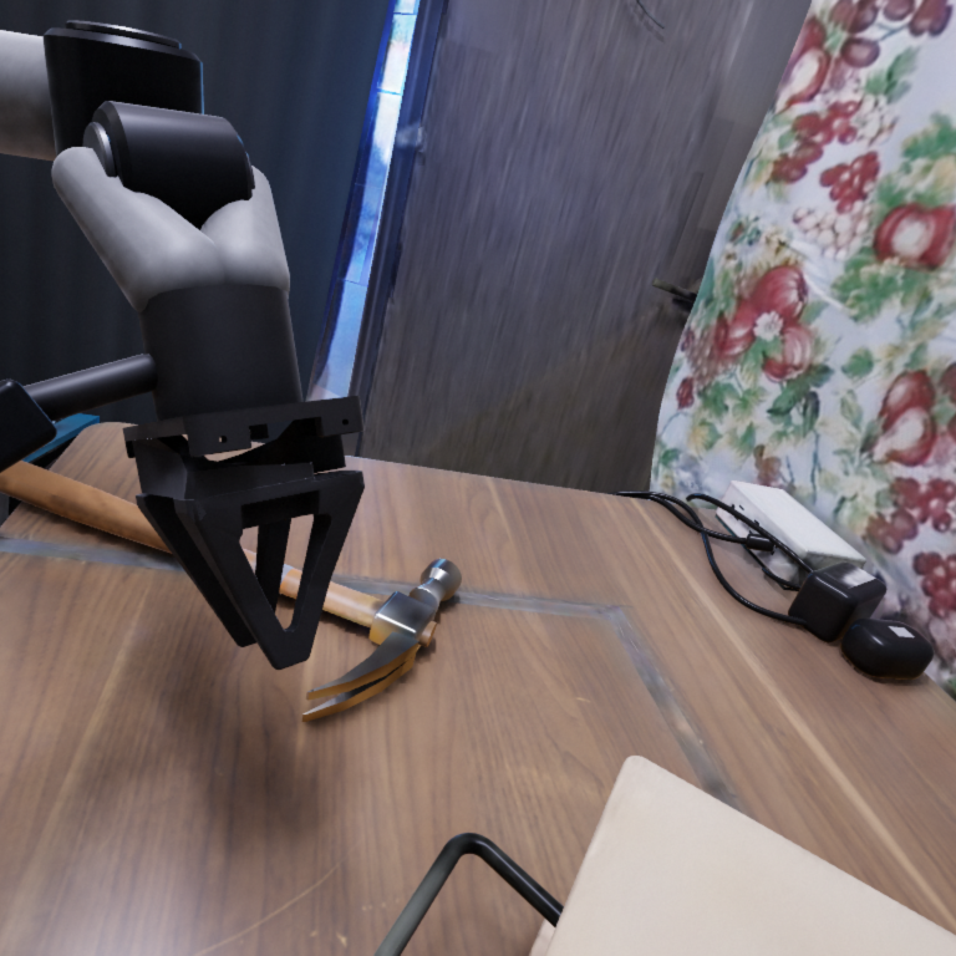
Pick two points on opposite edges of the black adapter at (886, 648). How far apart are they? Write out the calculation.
True span ≈ 5.0 cm
Edges: (884, 678), (890, 619)
Span in pixels = √((890 − 884)² + (678 − 619)²) = 59 px
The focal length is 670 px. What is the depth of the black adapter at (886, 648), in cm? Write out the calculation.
Distance = focal length × true span ÷ span in pixels = 670 × 5.0 ÷ 59 = 56.8 cm
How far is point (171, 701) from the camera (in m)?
0.368
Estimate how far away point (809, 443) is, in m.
0.740
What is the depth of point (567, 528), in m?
0.653
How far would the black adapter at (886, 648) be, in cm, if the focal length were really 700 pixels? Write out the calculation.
Distance = focal length × true span ÷ span in pixels = 700 × 5.0 ÷ 59 = 59.3 cm
